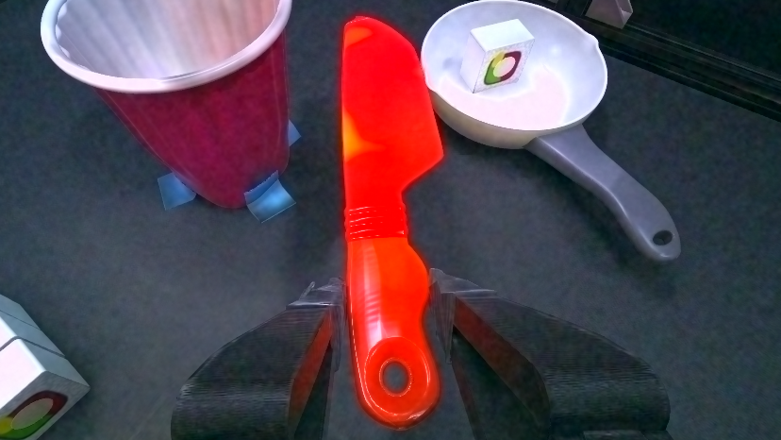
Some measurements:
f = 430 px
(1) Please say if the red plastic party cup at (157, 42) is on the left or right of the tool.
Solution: left
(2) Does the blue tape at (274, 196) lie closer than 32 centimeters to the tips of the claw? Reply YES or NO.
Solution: YES
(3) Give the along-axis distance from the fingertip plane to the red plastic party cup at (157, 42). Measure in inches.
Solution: roughly 5.0 inches
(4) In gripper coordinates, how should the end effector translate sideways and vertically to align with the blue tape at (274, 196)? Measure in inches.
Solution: left by 2.3 inches, down by 0.7 inches
